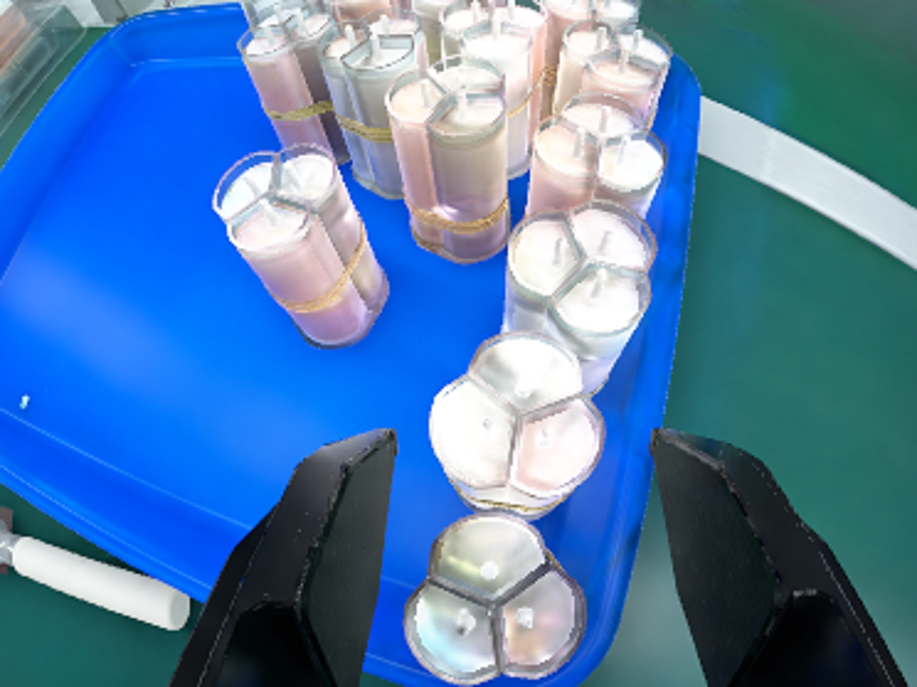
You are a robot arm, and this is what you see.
> Is the tool tip left of pixel (149, 82)? Yes or no?
No
> My fingers vs pixel (548, 70): how far apart, left to right in centimetres? Reply in plain English.
I'd say 1.3 cm to the right.
> In the image seen by the wrist camera, must the arm shift upward or downward to aim at pixel (149, 82)? Reply in plain English.
Move up in the image.
> To point my fingers straight at pixel (548, 70), up or down in my image? Reply in plain English.
That's a move up.
